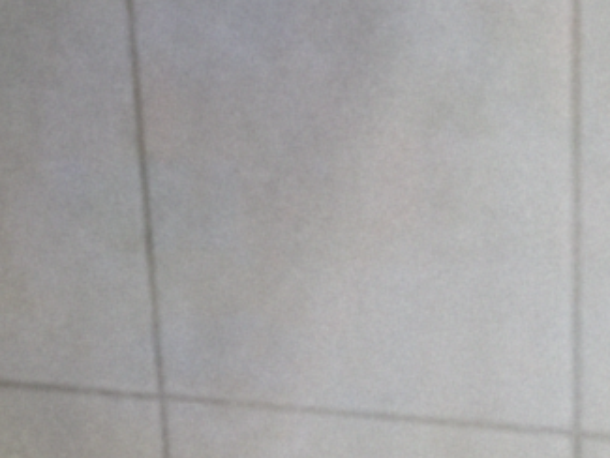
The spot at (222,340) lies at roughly 45.8 cm from the camera.
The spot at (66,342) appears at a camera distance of 47.5 cm.
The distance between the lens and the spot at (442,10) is 41.5 cm.
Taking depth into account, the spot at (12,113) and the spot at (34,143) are 0.9 cm apart.
